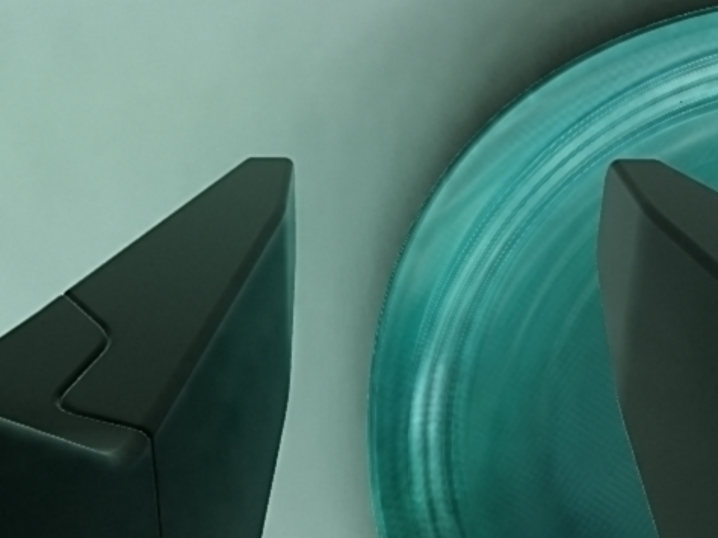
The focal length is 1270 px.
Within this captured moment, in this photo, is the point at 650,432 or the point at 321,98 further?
the point at 321,98

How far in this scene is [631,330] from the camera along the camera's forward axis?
3.95 inches

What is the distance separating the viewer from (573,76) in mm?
241

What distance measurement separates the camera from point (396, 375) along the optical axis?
0.823 ft

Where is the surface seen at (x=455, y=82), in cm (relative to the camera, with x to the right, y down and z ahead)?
(2.0, -3.8, 26.1)

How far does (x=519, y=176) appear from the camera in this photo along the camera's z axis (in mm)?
247

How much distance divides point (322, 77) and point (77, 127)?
0.169 ft

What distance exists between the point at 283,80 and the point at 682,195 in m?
0.168

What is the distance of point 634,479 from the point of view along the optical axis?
0.279 meters

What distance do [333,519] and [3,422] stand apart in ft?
0.793

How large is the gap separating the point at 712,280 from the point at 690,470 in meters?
0.015

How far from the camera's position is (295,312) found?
26.9cm

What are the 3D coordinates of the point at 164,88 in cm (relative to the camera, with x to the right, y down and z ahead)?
(-4.0, -3.7, 25.7)

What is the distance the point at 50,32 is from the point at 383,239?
0.081 metres

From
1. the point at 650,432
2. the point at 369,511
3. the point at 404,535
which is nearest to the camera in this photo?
the point at 650,432

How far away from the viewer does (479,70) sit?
26.1 cm

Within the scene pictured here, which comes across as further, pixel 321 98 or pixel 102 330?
pixel 321 98

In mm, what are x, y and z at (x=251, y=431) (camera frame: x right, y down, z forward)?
(-8, 11, 89)

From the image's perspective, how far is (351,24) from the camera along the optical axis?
0.257 metres

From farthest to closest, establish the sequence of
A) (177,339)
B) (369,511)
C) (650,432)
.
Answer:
(369,511), (650,432), (177,339)

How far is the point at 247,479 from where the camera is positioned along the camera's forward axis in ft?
0.290
